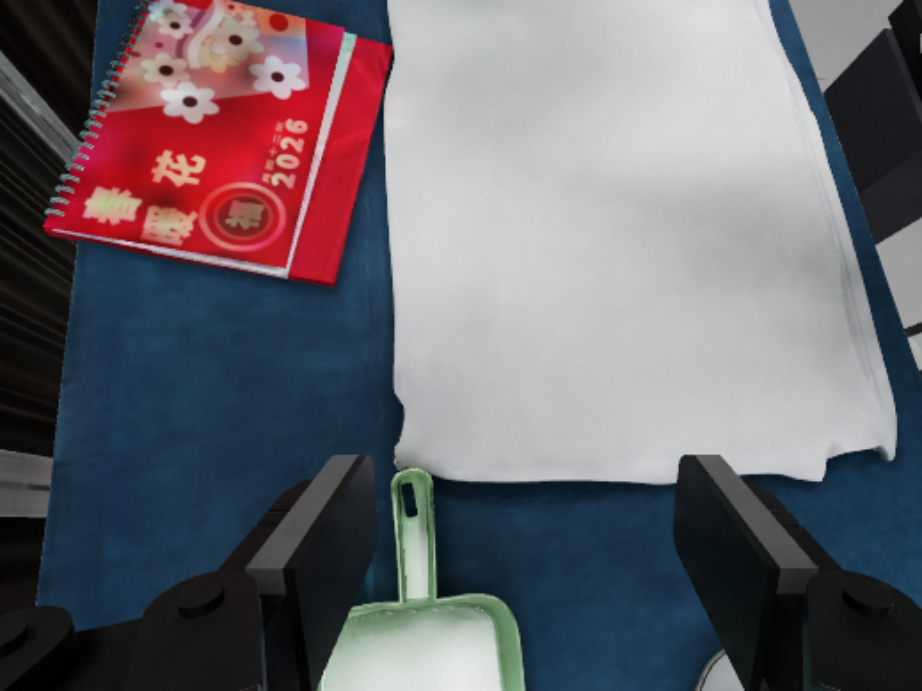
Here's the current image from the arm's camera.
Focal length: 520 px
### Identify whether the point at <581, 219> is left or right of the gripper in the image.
right

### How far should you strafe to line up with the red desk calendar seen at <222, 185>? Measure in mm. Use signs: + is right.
-196

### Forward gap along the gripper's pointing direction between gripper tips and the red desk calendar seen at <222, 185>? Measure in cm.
27.1

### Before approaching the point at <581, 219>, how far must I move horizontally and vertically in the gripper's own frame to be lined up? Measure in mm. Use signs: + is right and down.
[48, -51]

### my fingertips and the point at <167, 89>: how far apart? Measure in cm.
41.0

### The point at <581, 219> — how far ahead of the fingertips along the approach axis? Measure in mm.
315

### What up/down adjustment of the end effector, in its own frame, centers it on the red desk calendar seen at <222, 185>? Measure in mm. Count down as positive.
-73

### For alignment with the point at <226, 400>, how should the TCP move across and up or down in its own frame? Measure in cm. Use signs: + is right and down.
[-17.9, 5.5]

